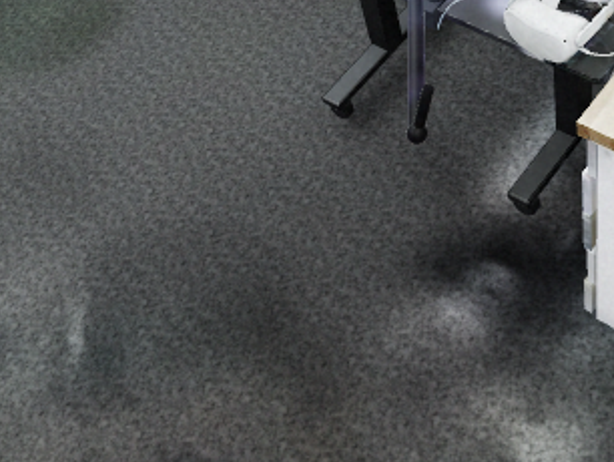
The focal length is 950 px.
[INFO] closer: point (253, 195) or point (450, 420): point (450, 420)
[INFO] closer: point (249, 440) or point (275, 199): point (249, 440)
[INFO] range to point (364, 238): 9 feet
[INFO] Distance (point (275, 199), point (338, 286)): 1 foot
